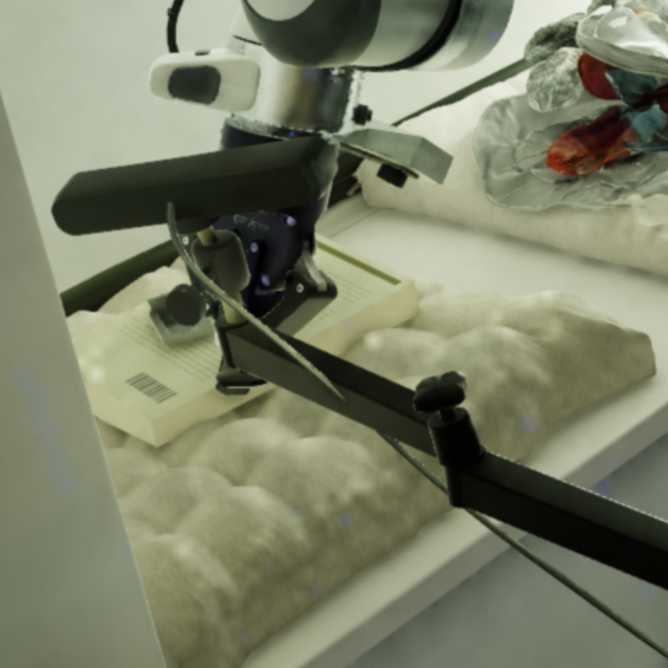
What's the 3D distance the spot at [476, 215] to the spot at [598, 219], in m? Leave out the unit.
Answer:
0.16
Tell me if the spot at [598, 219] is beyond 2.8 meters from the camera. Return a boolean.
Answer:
False
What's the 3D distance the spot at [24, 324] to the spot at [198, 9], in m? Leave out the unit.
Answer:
0.67
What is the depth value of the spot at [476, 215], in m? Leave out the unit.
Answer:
1.70
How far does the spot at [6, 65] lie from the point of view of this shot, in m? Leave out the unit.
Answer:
1.52
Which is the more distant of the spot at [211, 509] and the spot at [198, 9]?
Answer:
spot at [198, 9]
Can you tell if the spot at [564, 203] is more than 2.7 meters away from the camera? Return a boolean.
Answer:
False
